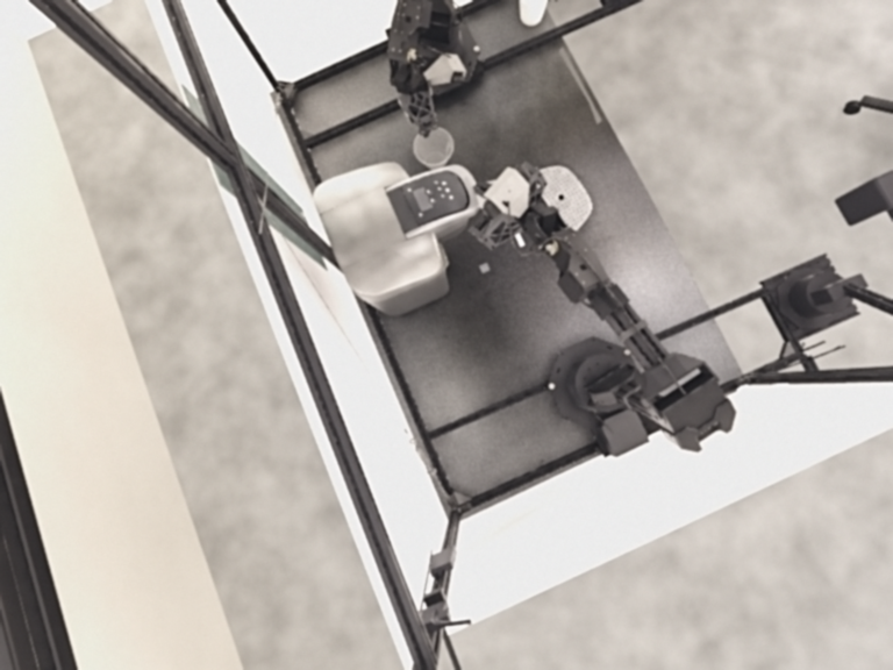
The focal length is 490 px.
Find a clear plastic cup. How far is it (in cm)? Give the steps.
Position in the image: (435, 158)
Endpoints: (422, 162), (445, 131)
Apparent span = √((445 - 422)² + (162 - 131)²) = 39 px
Real span ≈ 9.7 cm
Distance = focal length × real span / apparent span = 490 × 9.7 / 39 = 121.9 cm
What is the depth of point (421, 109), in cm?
106.9
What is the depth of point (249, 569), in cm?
189.0
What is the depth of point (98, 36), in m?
0.366
